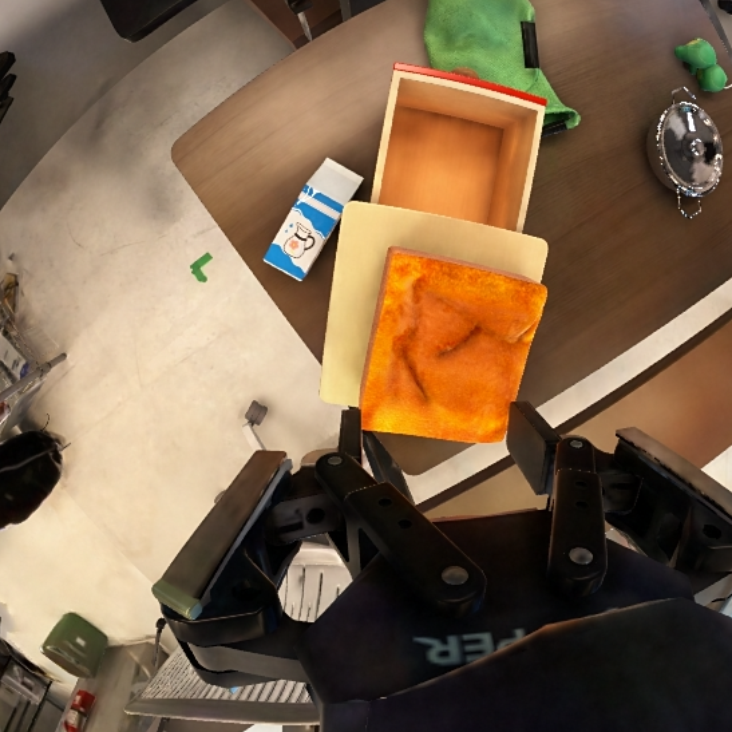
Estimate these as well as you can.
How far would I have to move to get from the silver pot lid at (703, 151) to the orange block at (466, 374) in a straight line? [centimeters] 36.4
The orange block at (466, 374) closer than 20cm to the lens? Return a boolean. False
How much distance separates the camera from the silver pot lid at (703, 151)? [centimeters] 29.4
